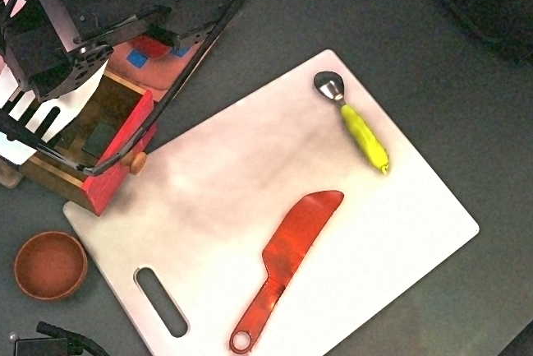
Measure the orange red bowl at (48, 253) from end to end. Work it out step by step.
Actual size ≈ 6.7 cm
Edge pixels: (35, 236), (65, 297)
Size in the image = √((65 − 35)² + (297 − 236)²) = 68 px
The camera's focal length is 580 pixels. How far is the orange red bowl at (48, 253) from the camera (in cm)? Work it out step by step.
Depth = focal length × actual size ÷ size in the image = 580 × 6.7 ÷ 68 = 57.1 cm
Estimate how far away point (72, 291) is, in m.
0.55
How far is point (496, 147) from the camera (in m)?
0.68
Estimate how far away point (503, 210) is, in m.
0.66
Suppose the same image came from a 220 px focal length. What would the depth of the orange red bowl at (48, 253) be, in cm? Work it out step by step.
Depth = focal length × actual size ÷ size in the image = 220 × 6.7 ÷ 68 = 21.7 cm
